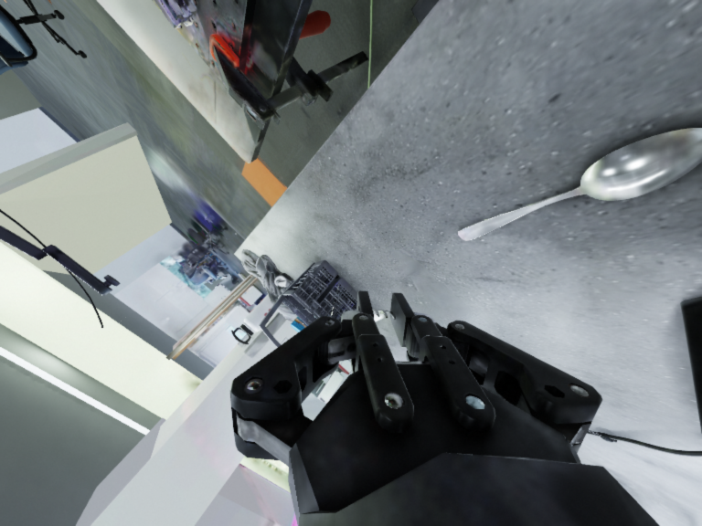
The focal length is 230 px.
Looking at the image, is the silver spoon at (600,179) situated on the gripper's left or right?

Right

how to center the jaws on the robot desk at (203,54)? left or right, up or down, how much

206 millimetres to the left and 255 millimetres up

Horizontal alignment with the grey cutlery box at (313,299) requires moving which way, left or right?

Left

In the approach direction, what's the distance between the fingertips and the robot desk at (203,54)?

219 millimetres

What's the approach-axis offset to the silver spoon at (600,179) from the fingertips?

13 millimetres

From the tips of the fingers, how far forward along the approach axis is the grey cutlery box at (313,299)?

351 millimetres

How big a vertical shift, in the gripper's frame, aims the gripper at the silver spoon at (600,179)?

89 millimetres up

